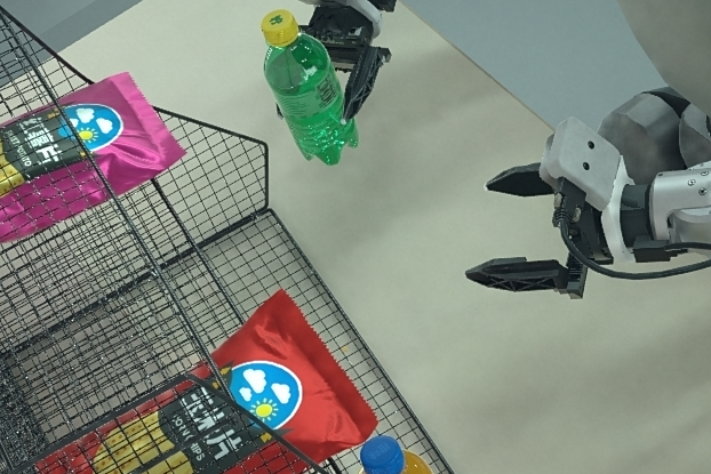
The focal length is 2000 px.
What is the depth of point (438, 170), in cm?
179.1
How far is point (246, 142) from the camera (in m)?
1.874
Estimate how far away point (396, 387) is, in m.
1.634
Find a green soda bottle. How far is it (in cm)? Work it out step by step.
Location: (309, 81)
Opposite edges: (281, 110), (340, 83)
Size in pixels = sqrt((340 - 281)^2 + (110 - 83)^2) = 65 px
True size ≈ 5.7 cm
Depth = focal length * true size / size in pixels = 2000 * 5.7 / 65 = 175.4 cm
